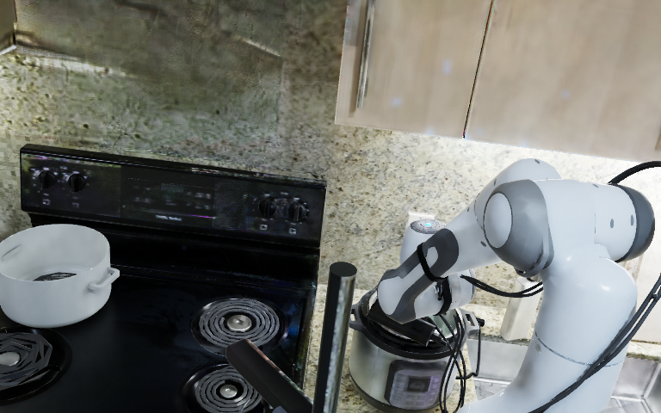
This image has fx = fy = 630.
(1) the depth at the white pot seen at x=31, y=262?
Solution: Approx. 152.5 cm.
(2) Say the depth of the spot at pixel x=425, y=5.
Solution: Approx. 111.5 cm.
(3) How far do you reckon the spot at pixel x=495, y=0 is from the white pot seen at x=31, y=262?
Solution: Approx. 120.5 cm.
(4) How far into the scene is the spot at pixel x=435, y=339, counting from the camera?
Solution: Approx. 120.8 cm.
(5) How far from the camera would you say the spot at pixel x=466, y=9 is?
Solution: Approx. 111.3 cm.
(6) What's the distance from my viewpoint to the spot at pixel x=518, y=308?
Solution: Approx. 157.0 cm.
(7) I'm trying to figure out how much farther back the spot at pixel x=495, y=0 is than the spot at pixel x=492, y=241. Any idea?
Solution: Approx. 31.4 cm.
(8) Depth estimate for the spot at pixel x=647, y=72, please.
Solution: Approx. 113.8 cm.
